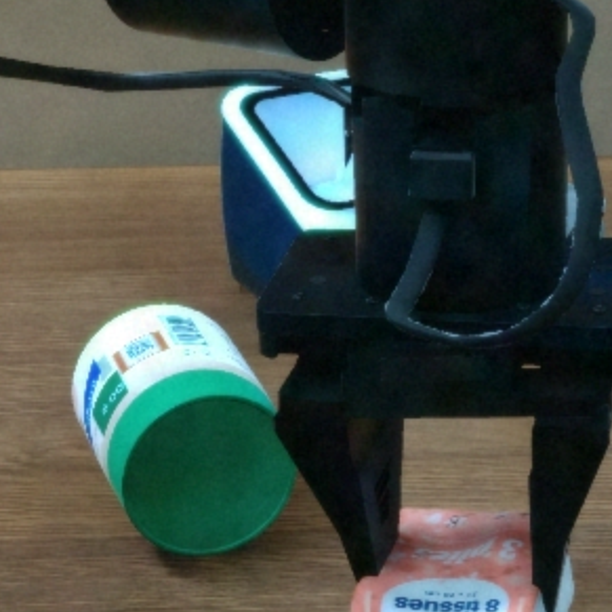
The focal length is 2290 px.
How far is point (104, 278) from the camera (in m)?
1.047
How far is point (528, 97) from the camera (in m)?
0.582
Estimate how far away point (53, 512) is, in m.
0.854
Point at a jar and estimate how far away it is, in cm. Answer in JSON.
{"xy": [112, 383], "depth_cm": 82.5}
